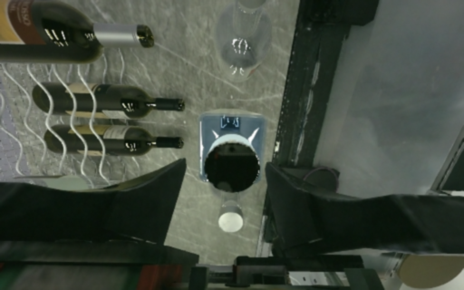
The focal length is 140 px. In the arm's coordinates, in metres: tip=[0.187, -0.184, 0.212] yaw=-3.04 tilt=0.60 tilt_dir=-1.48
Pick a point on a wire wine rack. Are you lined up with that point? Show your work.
Wire wine rack: at (41, 164)
Where the gripper would land if lowered vertically: (227, 126)
Error right in the picture ≈ -0.373 m
Error up in the picture ≈ -0.072 m
Picture right, in the arm's axes = (cos(yaw), sin(yaw)) = (cos(-3.04), sin(-3.04)) = (-0.995, -0.101)
Picture up, in the arm's axes = (-sin(yaw), cos(yaw)) = (0.101, -0.995)
Move = error right * picture right + error up * picture up = -0.373 * (-0.995, -0.101) + (-0.072) * (0.101, -0.995) = (0.364, 0.109) m
New position = tip + move = (0.187, -0.184) + (0.364, 0.109) = (0.551, -0.075) m
Distance to move = sqrt(0.364^2 + 0.109^2) = 0.380 m
Lined up (within 0.02 m)? 0.380 >= 0.02, so no
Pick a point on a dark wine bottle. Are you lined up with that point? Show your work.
Dark wine bottle: at (124, 106)
Where the gripper would land if lowered vertically: (227, 126)
Error right in the picture ≈ -0.213 m
Error up in the picture ≈ 0.046 m
Picture right, in the arm's axes = (cos(yaw), sin(yaw)) = (cos(-3.04), sin(-3.04)) = (-0.995, -0.101)
Picture up, in the arm's axes = (-sin(yaw), cos(yaw)) = (0.101, -0.995)
Move = error right * picture right + error up * picture up = -0.213 * (-0.995, -0.101) + 0.046 * (0.101, -0.995) = (0.217, -0.024) m
New position = tip + move = (0.187, -0.184) + (0.217, -0.024) = (0.404, -0.208) m
Distance to move = sqrt(0.217^2 + (-0.024)^2) = 0.218 m
Lined up (within 0.02 m)? 0.218 >= 0.02, so no
